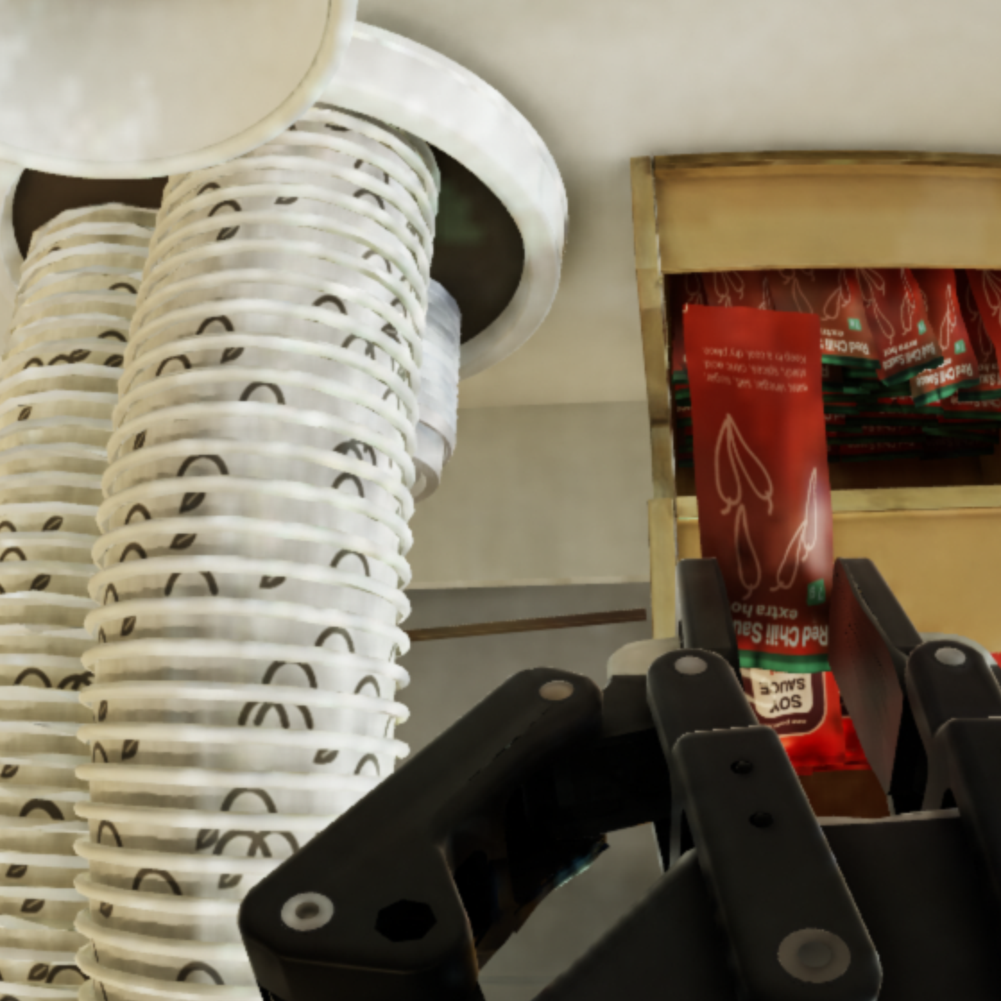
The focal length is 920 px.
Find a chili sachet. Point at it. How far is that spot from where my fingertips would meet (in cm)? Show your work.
Where the fingertips would meet: at (771, 611), depth ~ 17.0 cm
Chili sachet: at (769, 409), depth ~ 17.0 cm
Forward = object depth - fingertip depth = 17.0 - 17.0 = 0.0 cm
Right of the fingertips ~ 0.0 cm
Down from the fingertips ~ -3.8 cm
Distance = sqrt(forward**2 + right**2 + down**2) = sqrt(0.0**2 + 0.0**2 + (-3.8)**2) = 3.8 cm
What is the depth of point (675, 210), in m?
0.302
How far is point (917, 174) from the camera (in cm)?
29.8
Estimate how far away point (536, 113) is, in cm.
28.5
